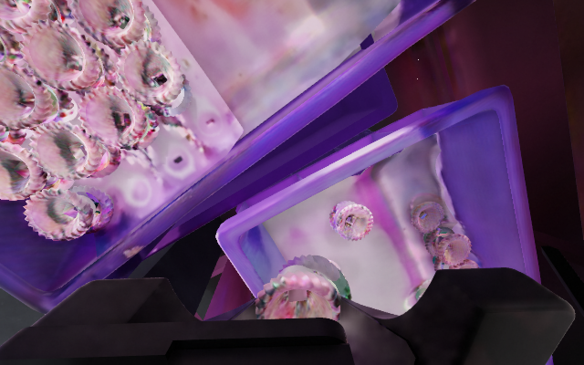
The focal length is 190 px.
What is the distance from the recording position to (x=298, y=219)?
348mm

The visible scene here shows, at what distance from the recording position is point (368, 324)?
0.083 m

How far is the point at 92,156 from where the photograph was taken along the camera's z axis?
201 mm

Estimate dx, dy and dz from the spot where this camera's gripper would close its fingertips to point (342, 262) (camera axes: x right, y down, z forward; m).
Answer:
(0.098, 0.071, 0.238)

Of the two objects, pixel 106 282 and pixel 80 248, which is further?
pixel 80 248

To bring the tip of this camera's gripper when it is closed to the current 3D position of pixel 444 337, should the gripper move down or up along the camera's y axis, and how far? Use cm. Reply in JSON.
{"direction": "up", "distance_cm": 5.2}

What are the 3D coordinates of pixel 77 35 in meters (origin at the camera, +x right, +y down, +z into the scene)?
(-0.204, -0.140, 0.179)

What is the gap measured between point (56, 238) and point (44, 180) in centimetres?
6.6

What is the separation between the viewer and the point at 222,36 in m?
0.265

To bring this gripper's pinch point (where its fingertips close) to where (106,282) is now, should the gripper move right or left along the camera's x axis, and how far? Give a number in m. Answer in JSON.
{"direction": "left", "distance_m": 0.046}

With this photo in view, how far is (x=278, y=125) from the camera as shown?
0.607ft

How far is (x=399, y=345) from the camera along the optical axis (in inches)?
2.40

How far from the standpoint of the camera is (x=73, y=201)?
208mm

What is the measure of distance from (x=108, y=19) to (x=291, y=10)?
21.6 centimetres

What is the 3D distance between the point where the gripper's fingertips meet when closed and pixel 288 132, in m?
0.146

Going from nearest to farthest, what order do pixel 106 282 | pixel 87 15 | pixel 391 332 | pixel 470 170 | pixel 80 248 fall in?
1. pixel 106 282
2. pixel 391 332
3. pixel 87 15
4. pixel 80 248
5. pixel 470 170

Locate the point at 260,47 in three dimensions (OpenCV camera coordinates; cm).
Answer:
(-4.5, -19.4, 27.2)

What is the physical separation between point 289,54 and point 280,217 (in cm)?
26.0

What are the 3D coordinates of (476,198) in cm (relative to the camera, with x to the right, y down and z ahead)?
(29.7, 2.6, 30.4)

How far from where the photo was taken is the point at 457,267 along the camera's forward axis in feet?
1.129

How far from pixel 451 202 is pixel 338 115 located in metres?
0.276

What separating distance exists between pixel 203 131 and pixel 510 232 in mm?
470

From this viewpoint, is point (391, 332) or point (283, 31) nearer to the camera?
point (391, 332)

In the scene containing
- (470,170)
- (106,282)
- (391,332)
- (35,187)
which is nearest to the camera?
(106,282)

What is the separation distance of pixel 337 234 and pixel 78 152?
388mm

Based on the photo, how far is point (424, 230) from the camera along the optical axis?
13.91 inches

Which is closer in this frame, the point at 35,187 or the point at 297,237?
the point at 35,187
